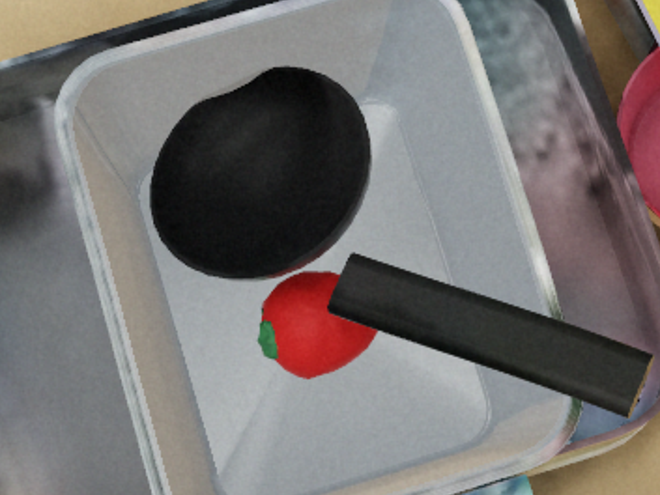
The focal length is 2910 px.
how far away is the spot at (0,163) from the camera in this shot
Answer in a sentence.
Seen from the camera, the spot at (0,163) lies at a depth of 123 cm.
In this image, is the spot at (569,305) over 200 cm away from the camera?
No
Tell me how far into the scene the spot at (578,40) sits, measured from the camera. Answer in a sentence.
The estimated depth of the spot at (578,40) from the camera is 118 cm.
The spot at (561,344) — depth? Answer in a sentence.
Measured from the camera, the spot at (561,344) is 111 cm away.
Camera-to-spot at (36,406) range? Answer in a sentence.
The estimated depth of the spot at (36,406) from the camera is 121 cm.
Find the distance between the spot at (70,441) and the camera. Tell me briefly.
The depth of the spot at (70,441) is 120 cm.
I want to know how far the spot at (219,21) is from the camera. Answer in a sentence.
Looking through the camera, the spot at (219,21) is about 114 cm away.
